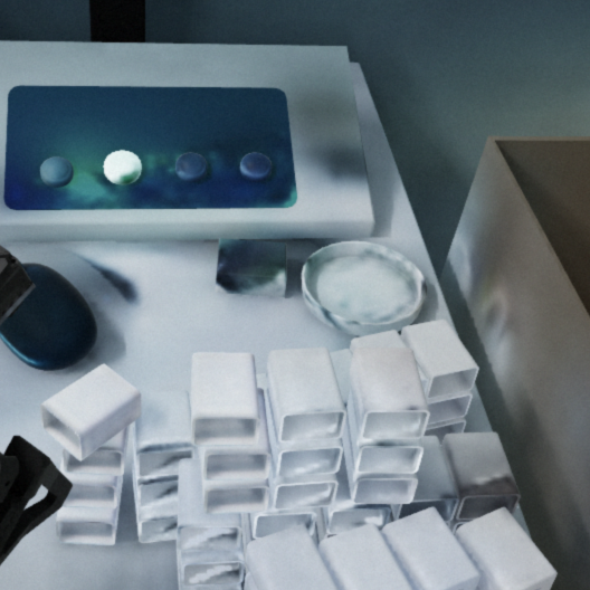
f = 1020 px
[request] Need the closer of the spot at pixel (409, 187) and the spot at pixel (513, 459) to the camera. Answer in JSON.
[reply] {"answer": "spot at pixel (513, 459)"}
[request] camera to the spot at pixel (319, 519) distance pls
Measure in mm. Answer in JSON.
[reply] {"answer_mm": 590}
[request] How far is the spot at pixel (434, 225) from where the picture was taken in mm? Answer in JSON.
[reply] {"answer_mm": 1264}
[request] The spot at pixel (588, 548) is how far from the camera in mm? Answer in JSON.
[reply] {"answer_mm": 653}
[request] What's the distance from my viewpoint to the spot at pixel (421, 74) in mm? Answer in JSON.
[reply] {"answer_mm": 1113}
